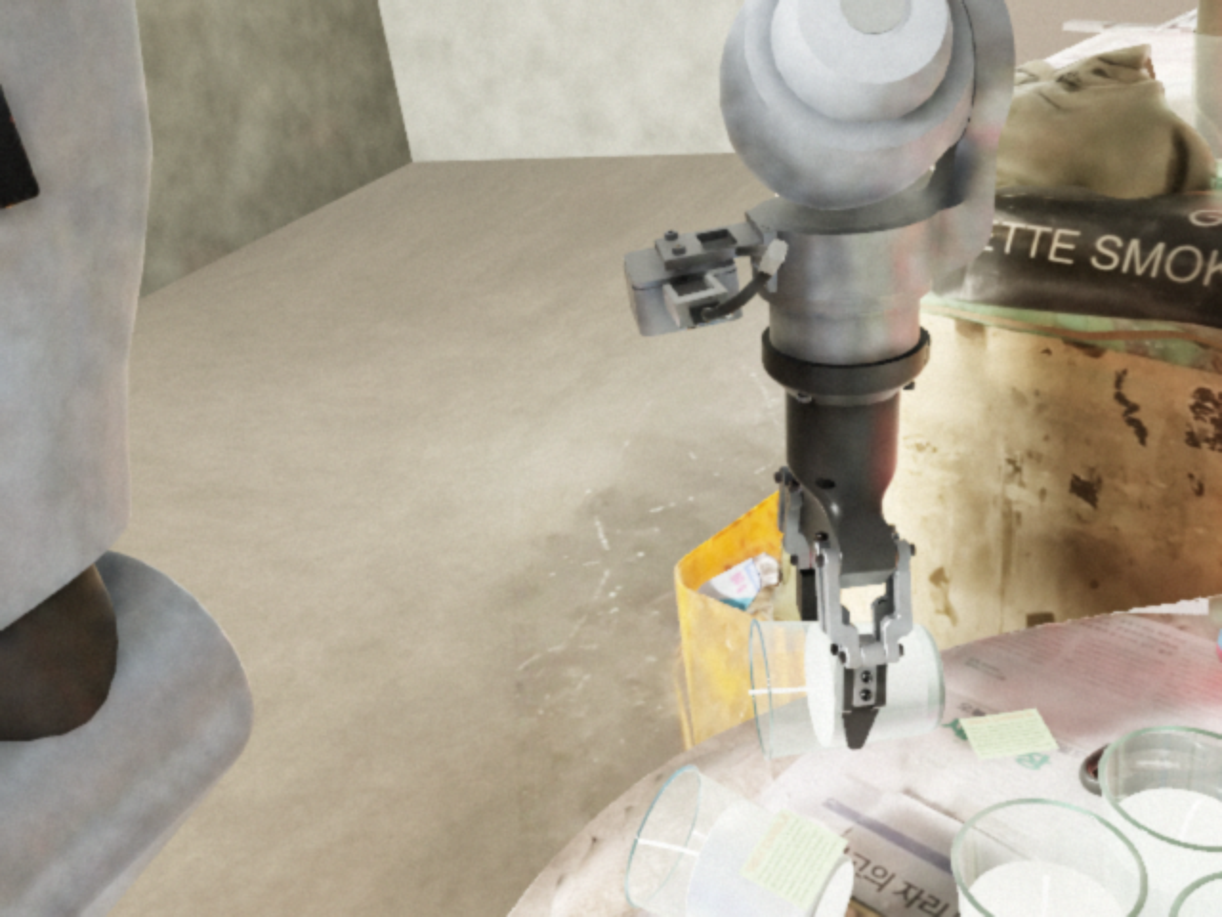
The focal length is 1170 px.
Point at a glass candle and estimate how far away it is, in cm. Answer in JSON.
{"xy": [800, 719], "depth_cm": 54.5}
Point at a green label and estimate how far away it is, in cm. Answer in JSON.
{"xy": [793, 847], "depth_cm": 50.1}
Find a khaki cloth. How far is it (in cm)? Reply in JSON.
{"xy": [1114, 111], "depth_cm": 81.8}
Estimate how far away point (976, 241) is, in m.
0.464
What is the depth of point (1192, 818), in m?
0.491
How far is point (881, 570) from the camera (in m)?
0.494
